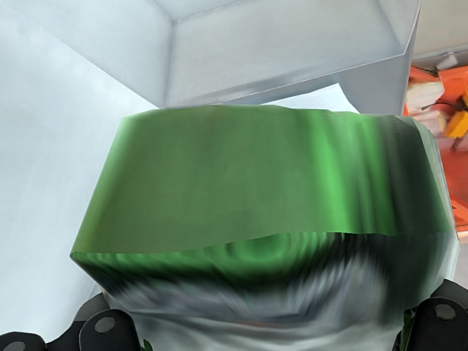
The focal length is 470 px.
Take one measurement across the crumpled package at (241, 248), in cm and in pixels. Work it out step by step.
Actual span ≈ 9.0 cm
Endpoints: (71, 248), (460, 248)
Span in the image = 460 − 71 = 389 px
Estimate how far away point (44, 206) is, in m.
0.188
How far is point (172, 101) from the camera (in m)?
0.246
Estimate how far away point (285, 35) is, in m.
0.227
